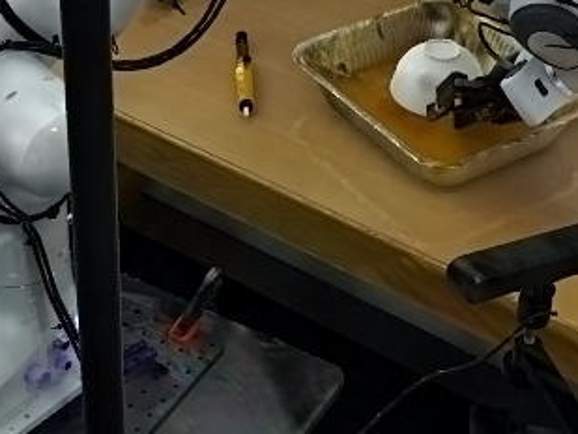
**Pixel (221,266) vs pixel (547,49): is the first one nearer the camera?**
No.

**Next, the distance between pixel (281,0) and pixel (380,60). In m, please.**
Close to 0.21 m.

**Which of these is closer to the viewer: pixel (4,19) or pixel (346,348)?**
Pixel (4,19) is the nearer one.

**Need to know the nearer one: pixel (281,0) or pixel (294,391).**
Going with pixel (294,391).

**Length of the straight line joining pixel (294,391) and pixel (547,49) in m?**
Around 0.47 m.

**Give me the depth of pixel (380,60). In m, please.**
About 2.21 m from the camera.

